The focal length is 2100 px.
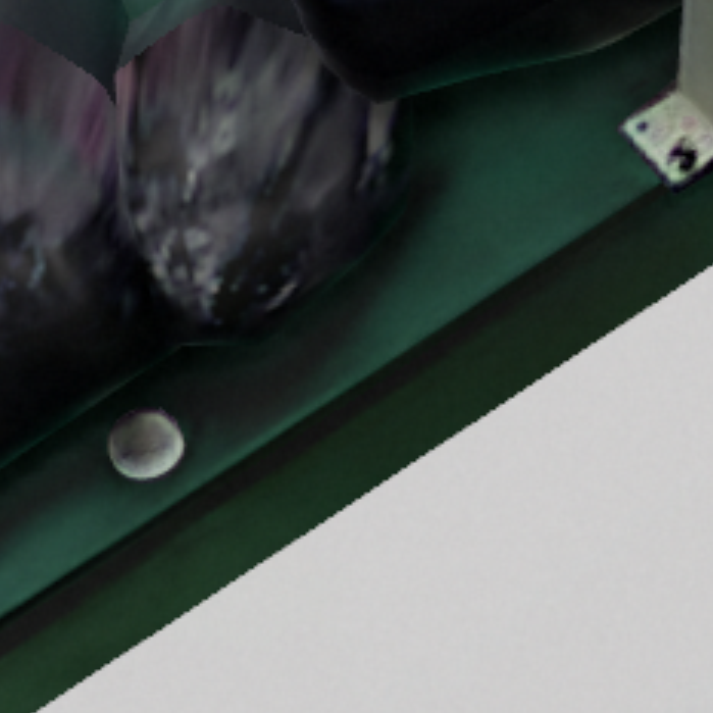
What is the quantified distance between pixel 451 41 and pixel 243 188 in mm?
109

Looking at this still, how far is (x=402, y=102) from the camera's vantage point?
37.74 inches

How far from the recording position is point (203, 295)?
0.888m

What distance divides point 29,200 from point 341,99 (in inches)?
6.16

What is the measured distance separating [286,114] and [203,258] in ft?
0.259

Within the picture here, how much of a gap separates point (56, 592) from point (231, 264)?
164mm

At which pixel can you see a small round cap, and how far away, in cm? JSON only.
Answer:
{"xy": [142, 436], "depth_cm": 92.5}

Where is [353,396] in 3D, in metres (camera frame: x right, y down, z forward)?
(-0.001, 0.018, 0.945)

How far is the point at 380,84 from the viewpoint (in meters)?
0.901

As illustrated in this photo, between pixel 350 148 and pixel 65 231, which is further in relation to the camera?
pixel 350 148

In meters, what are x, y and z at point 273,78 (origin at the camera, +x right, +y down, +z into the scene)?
(-0.037, -0.124, 0.932)

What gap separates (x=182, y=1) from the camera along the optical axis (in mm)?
1012

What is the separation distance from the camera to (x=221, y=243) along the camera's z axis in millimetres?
889

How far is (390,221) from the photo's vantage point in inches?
37.12

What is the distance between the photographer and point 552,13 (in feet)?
2.992

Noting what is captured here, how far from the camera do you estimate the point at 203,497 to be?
93.2 cm
